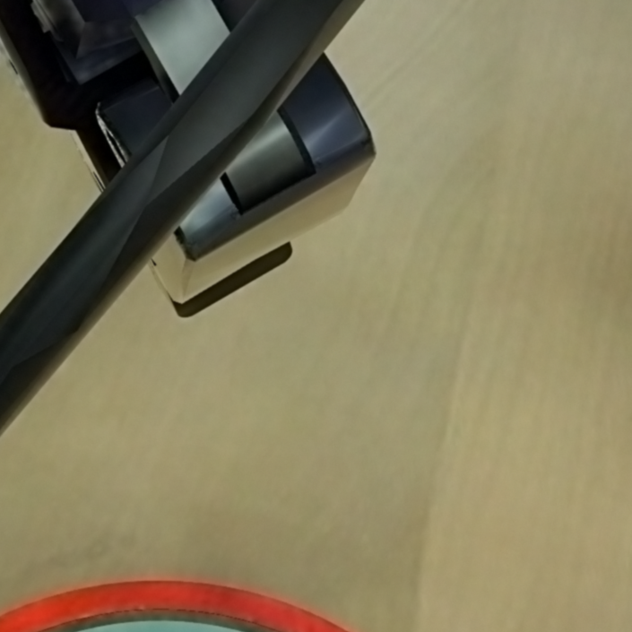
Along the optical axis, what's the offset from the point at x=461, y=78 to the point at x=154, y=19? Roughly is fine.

-25cm

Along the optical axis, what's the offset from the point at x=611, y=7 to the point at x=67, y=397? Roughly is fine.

-8cm

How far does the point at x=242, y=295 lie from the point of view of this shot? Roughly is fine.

53cm

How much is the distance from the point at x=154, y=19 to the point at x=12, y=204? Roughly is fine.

22cm

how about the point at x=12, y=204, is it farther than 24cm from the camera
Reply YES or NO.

YES

